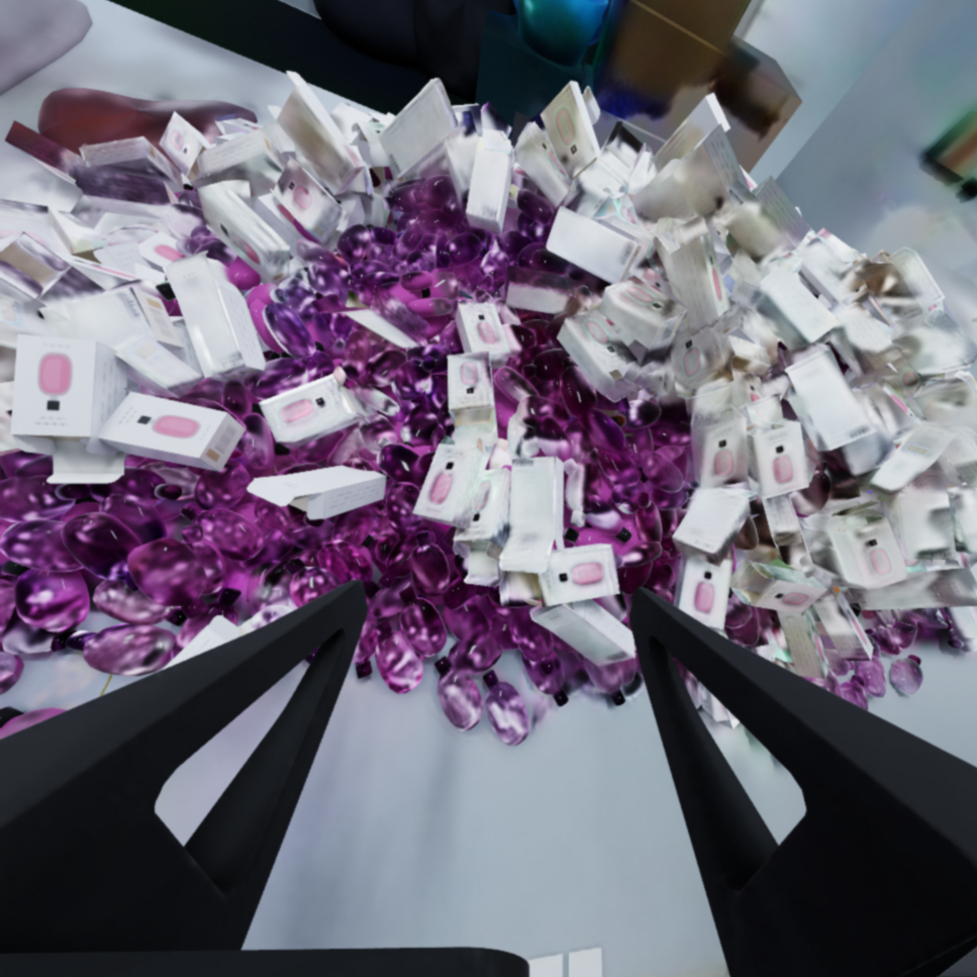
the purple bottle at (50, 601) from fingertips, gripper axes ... left by 15.3 inches, then down by 4.8 inches, then forward by 5.2 inches
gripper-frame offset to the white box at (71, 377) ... left by 13.5 inches, then up by 2.1 inches, then forward by 7.5 inches
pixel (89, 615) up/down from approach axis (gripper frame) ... down by 5.9 inches
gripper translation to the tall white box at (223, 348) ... left by 11.1 inches, then up by 2.9 inches, then forward by 10.7 inches
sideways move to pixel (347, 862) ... left by 5.7 inches
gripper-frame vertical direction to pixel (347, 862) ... down
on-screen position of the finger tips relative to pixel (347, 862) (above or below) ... above
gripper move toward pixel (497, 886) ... left by 0.5 inches, then down by 15.5 inches, then forward by 1.5 inches
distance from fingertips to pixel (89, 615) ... 17.2 inches
